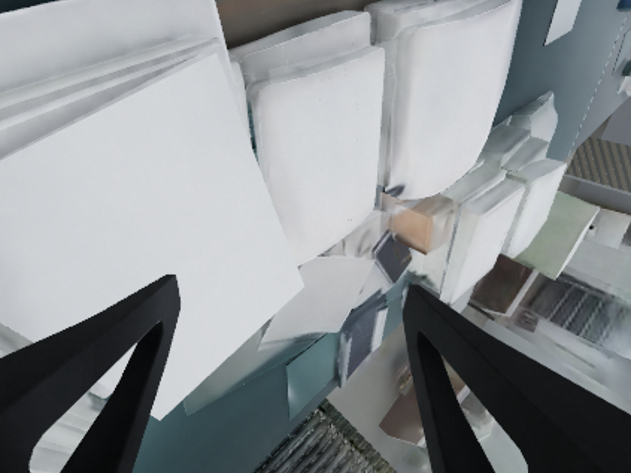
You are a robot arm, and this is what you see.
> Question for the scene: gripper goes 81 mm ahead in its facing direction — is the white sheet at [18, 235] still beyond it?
No.
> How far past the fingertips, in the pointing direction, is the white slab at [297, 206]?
256 mm.
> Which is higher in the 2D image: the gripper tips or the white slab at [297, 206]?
The white slab at [297, 206].
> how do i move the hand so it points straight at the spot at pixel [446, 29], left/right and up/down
Right by 160 mm; up by 65 mm.
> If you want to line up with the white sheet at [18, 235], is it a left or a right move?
Left.
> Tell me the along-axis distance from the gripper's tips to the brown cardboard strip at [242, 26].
297 mm.
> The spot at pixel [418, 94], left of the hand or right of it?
Right.
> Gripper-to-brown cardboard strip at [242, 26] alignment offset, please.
Left by 58 mm; up by 69 mm.
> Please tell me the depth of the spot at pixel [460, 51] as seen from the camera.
408 mm.
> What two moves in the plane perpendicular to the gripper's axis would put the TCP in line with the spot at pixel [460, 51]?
Right by 183 mm; up by 42 mm.
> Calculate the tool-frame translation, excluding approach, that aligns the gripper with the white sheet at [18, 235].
Left by 138 mm; down by 14 mm.
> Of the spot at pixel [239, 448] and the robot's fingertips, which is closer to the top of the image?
The robot's fingertips.
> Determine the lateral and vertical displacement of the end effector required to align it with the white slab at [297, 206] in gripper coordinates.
Left by 6 mm; down by 107 mm.
